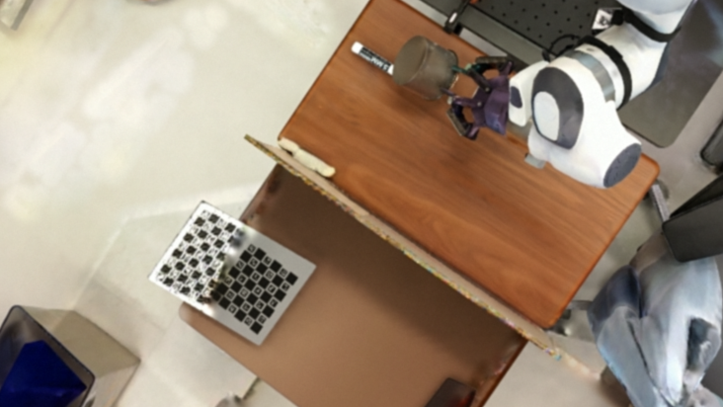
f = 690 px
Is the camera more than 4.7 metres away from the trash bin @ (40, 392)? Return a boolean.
false
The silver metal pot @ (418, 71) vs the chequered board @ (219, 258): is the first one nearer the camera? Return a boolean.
true
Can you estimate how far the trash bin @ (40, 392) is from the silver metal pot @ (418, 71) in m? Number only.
1.43
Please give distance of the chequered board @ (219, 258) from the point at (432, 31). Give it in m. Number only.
0.60
